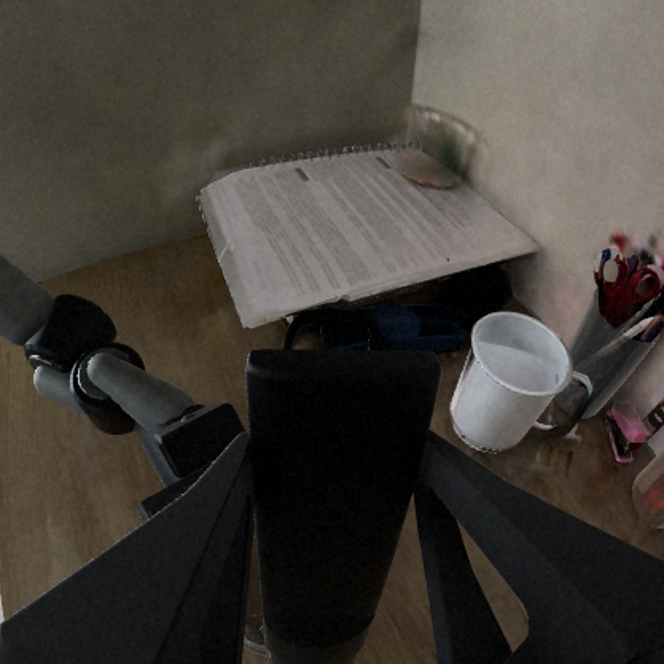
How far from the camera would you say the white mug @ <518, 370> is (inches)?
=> 15.2 inches
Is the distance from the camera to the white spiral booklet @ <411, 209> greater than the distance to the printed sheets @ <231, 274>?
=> yes
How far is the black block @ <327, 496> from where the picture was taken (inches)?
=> 4.0 inches
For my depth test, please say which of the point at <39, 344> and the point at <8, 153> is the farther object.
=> the point at <8, 153>
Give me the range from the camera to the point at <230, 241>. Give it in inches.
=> 17.1 inches
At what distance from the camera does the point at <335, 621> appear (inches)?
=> 5.2 inches
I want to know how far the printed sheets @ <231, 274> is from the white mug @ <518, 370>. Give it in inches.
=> 10.7 inches
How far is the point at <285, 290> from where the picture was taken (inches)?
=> 14.9 inches
